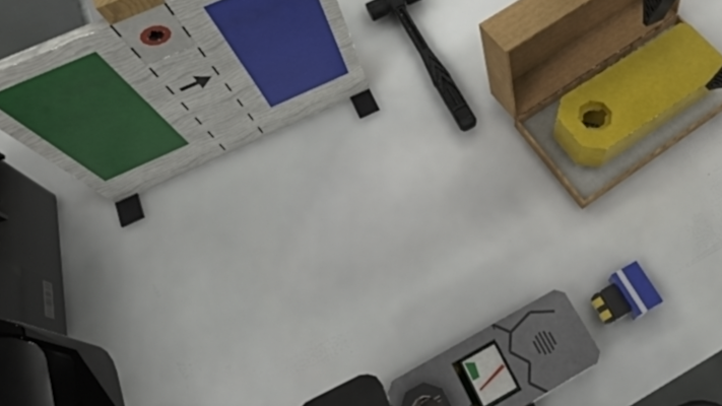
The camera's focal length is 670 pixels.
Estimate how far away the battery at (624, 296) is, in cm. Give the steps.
Actual size ≈ 5.7 cm
Edge pixels: (598, 312), (649, 281)
Size in pixels = √((649 - 598)² + (312 - 281)²) = 60 px
Distance = focal length · actual size / size in pixels = 670 · 5.7 / 60 = 63.6 cm
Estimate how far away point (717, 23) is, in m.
0.78
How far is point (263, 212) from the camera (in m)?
0.71
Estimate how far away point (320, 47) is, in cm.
66.3
